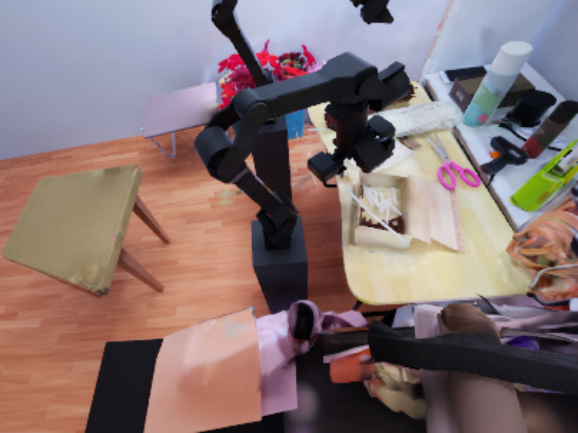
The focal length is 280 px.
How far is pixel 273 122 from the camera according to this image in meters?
1.005

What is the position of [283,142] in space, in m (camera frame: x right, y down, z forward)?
(-0.042, -0.274, 1.036)

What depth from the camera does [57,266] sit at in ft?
2.435

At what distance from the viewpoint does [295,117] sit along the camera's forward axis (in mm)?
1508

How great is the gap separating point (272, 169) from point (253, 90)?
2.429ft

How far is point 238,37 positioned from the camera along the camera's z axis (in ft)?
2.507

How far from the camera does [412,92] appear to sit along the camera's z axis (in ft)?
3.202

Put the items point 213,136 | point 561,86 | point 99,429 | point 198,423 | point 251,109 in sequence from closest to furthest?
point 251,109 < point 213,136 < point 198,423 < point 99,429 < point 561,86

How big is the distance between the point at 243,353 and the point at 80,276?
54.1cm

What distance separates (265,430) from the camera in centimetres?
57.1

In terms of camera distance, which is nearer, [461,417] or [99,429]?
[461,417]

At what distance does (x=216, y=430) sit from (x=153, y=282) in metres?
0.695

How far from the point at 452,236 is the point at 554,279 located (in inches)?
6.97

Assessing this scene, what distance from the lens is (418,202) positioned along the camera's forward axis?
75.6 cm

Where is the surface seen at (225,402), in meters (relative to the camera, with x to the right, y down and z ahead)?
(-0.133, 0.356, 0.526)

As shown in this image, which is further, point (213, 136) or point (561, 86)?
point (561, 86)

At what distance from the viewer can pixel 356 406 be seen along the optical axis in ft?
1.788
